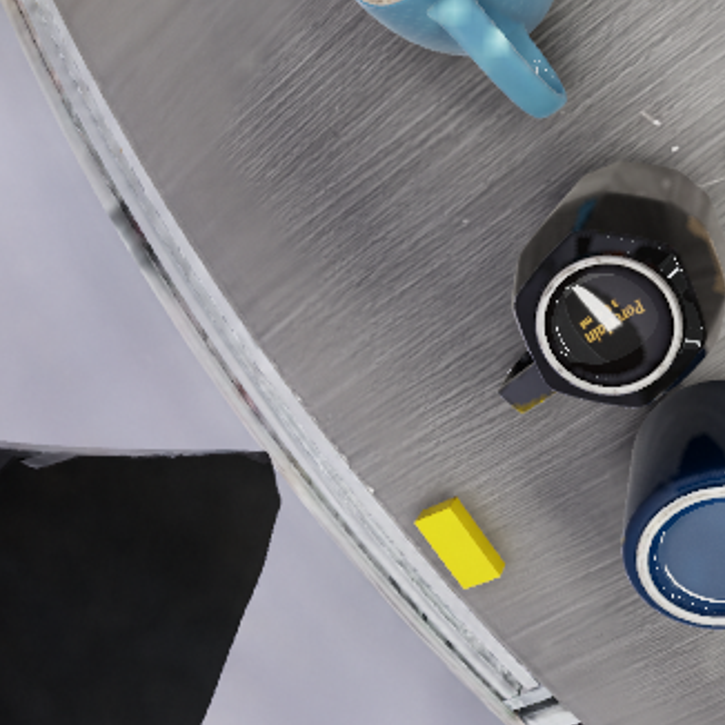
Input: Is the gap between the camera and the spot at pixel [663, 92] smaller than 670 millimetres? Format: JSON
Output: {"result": true}
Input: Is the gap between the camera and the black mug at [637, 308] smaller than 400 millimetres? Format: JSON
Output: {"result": true}
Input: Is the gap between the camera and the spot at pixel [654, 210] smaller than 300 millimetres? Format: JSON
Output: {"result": true}
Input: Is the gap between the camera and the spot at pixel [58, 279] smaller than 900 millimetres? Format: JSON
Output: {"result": true}
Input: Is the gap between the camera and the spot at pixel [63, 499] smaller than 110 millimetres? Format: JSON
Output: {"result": true}
